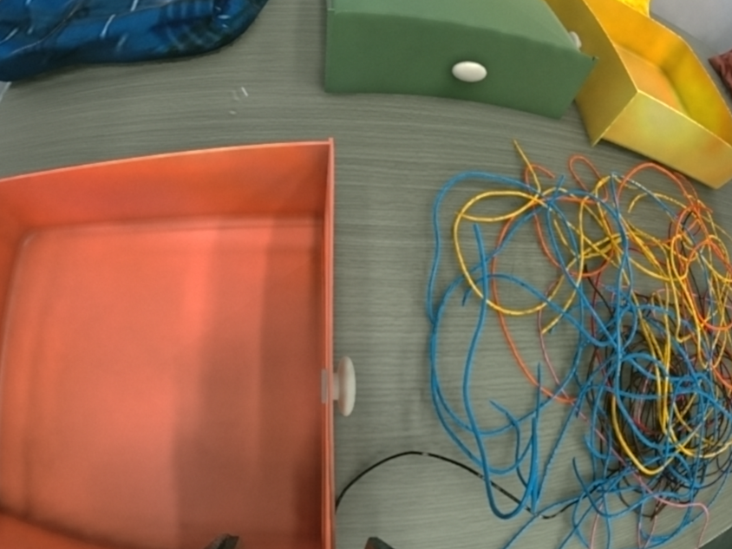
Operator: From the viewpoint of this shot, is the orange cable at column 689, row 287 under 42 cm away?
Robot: yes
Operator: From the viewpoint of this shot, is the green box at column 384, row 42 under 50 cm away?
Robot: yes
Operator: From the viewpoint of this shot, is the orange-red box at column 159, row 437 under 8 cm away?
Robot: no
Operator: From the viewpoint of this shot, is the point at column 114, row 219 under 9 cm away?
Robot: no
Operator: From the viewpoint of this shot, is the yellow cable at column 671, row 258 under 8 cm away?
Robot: no
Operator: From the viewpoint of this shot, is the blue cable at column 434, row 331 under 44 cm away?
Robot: yes
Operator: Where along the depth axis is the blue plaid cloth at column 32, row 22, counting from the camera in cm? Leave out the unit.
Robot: 19.6
